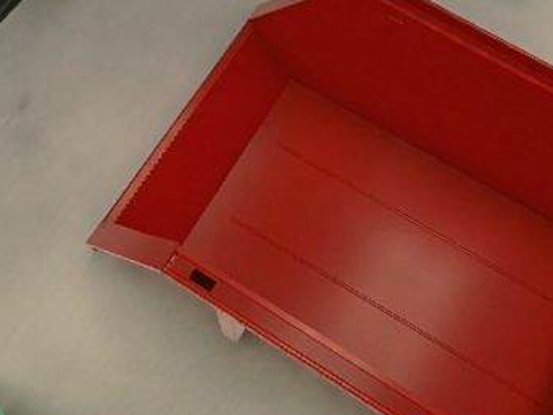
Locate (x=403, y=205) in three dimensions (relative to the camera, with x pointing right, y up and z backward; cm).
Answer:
(5.2, 0.1, -26.8)

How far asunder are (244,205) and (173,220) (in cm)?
3.0

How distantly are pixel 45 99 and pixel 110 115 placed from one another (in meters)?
0.030

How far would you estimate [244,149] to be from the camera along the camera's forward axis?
0.271 m

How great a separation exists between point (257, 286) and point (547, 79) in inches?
5.00

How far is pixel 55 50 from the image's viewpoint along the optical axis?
0.283 m

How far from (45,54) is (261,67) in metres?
0.099

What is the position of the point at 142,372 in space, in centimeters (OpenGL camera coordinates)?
(-5.0, -6.1, -24.5)

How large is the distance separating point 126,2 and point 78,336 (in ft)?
0.497

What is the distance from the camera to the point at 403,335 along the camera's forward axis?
25.2 cm

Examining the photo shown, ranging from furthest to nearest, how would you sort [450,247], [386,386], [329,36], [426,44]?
[450,247]
[329,36]
[426,44]
[386,386]

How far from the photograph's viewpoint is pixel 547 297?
25.9 centimetres

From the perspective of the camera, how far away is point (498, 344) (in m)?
0.253

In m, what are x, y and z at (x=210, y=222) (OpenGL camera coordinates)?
(-0.027, -0.006, -0.261)

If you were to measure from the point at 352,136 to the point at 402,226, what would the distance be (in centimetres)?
4.4

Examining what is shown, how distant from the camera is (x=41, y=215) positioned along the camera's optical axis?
26.0 centimetres

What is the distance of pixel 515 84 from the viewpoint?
210mm

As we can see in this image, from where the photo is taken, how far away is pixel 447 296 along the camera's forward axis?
258 millimetres

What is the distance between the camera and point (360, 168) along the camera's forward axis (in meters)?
0.272

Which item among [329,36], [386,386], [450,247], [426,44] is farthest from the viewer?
[450,247]

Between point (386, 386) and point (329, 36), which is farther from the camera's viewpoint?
point (329, 36)

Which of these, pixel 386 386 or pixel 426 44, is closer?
pixel 386 386

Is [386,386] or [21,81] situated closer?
[386,386]
